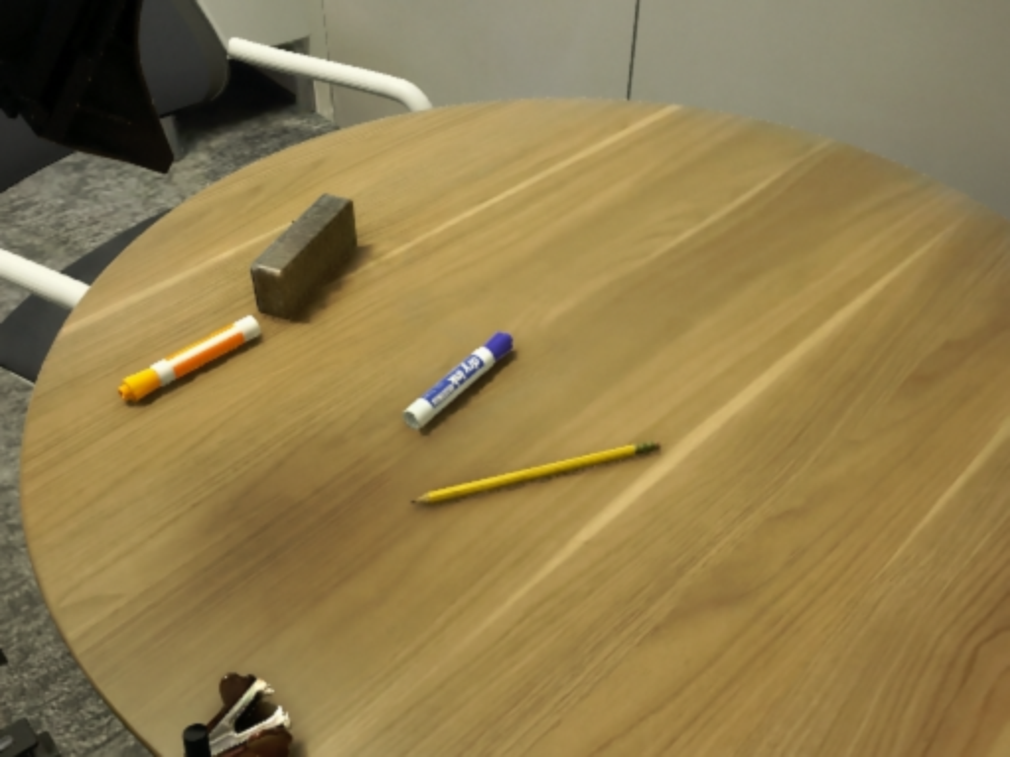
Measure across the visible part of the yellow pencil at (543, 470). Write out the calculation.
Physical span ≈ 18.7 cm
Opposite edges: (410, 502), (660, 443)
Span in the image = √((660 - 410)² + (502 - 443)²) = 257 px
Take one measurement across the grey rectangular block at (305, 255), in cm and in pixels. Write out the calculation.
Physical span ≈ 5.6 cm
Opposite edges: (282, 233), (327, 276)
Span in the image = √((327 - 282)² + (276 - 233)²) = 62 px
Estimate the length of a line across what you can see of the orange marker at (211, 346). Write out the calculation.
Physical span ≈ 9.1 cm
Opposite edges: (157, 375), (256, 323)
Span in the image = √((256 - 157)² + (375 - 323)²) = 112 px
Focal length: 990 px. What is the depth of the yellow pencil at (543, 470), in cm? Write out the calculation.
Distance from the camera = focal length · physical span / span in the image = 990 · 18.7 / 257 = 72.0 cm
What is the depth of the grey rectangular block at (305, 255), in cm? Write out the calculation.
Distance from the camera = focal length · physical span / span in the image = 990 · 5.6 / 62 = 89.4 cm
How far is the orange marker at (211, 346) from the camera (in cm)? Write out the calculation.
Distance from the camera = focal length · physical span / span in the image = 990 · 9.1 / 112 = 80.4 cm
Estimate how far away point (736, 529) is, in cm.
67.3
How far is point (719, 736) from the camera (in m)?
0.56
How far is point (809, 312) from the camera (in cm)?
85.7
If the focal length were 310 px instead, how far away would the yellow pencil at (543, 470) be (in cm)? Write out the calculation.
Distance from the camera = focal length · physical span / span in the image = 310 · 18.7 / 257 = 22.6 cm
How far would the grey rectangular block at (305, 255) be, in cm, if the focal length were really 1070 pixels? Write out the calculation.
Distance from the camera = focal length · physical span / span in the image = 1070 · 5.6 / 62 = 96.6 cm
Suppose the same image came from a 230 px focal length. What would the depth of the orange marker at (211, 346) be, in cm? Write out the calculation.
Distance from the camera = focal length · physical span / span in the image = 230 · 9.1 / 112 = 18.7 cm
